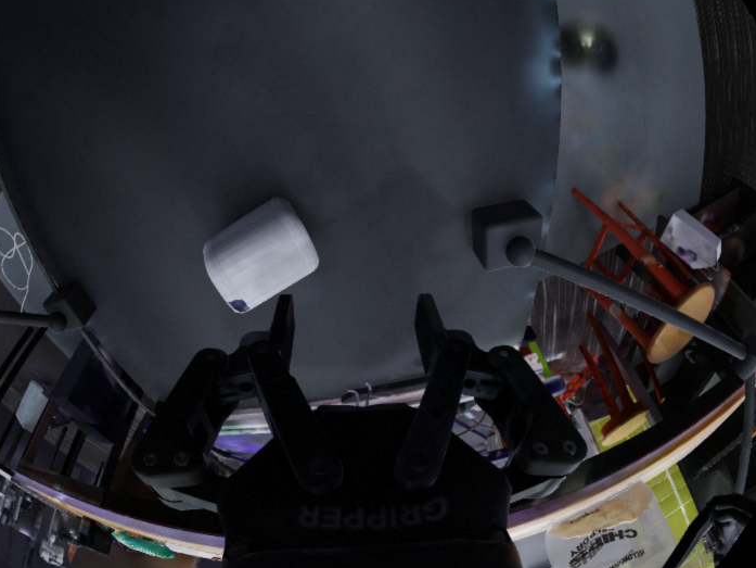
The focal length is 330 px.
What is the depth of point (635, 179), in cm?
103.6
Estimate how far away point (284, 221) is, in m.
0.24
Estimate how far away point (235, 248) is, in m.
0.23
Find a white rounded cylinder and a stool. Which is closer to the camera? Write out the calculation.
White rounded cylinder: pixel (255, 248), depth ≈ 22.9 cm
Stool: pixel (620, 421), depth ≈ 104.4 cm
Compare the depths: 22.9 < 104.4
Answer: white rounded cylinder
